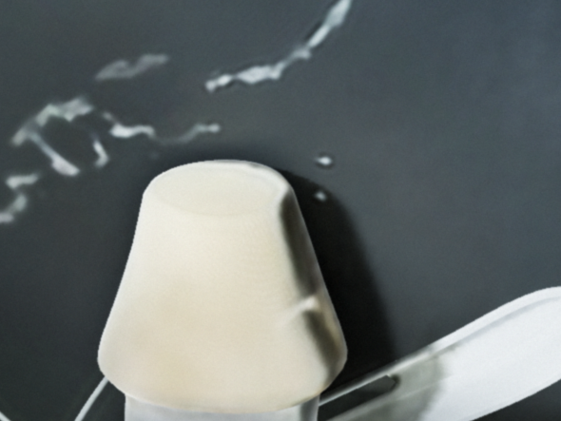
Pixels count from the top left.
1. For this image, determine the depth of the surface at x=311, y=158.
About 20.2 centimetres
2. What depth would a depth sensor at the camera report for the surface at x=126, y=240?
About 20.9 centimetres
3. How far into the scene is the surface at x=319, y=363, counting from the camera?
About 18.6 centimetres
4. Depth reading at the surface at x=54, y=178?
About 20.2 centimetres
